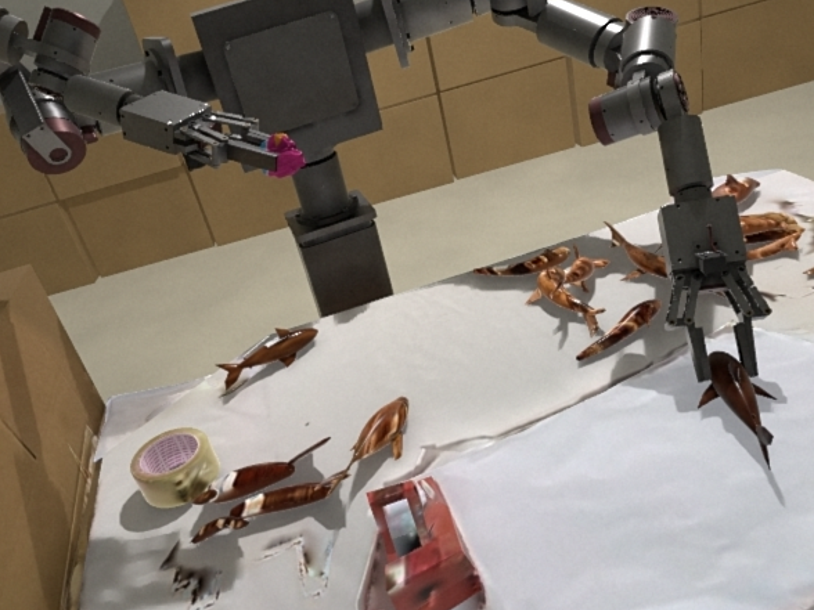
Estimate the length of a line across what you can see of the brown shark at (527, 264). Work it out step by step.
Physical size ~ 14.0 cm
Opposite edges: (489, 275), (570, 253)
Size in pixels = sqrt((570 - 489)**2 + (275 - 253)**2) = 84 px
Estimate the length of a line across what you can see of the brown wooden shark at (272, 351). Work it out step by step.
Physical size ~ 17.6 cm
Opposite edges: (224, 382), (313, 327)
Size in pixels = sqrt((313 - 224)**2 + (382 - 327)**2) = 105 px
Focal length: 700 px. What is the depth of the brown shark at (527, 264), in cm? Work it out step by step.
Distance = focal length * physical size / size in pixels = 700 * 14.0 / 84 = 116.7 cm
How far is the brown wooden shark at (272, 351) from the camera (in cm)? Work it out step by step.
Distance = focal length * physical size / size in pixels = 700 * 17.6 / 105 = 117.3 cm
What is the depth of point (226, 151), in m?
0.839
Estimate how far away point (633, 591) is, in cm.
60.7
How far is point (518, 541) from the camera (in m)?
0.700
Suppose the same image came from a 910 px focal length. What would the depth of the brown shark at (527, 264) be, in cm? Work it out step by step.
Distance = focal length * physical size / size in pixels = 910 * 14.0 / 84 = 151.7 cm
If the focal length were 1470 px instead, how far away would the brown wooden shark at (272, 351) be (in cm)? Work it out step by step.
Distance = focal length * physical size / size in pixels = 1470 * 17.6 / 105 = 246.4 cm
